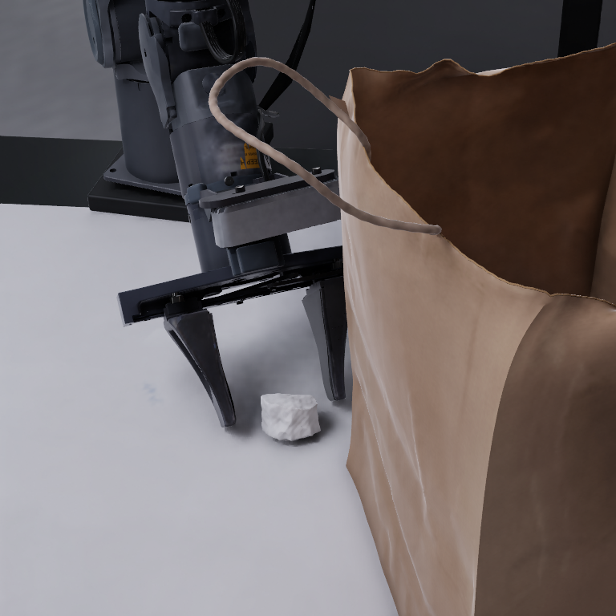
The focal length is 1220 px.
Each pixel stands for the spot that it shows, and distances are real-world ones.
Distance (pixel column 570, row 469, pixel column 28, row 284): 52.0 cm
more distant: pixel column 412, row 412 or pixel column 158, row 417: pixel column 158, row 417
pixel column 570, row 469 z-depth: 44.9 cm
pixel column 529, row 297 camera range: 41.9 cm
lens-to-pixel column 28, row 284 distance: 87.0 cm
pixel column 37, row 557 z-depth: 67.4 cm
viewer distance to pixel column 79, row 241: 90.9 cm
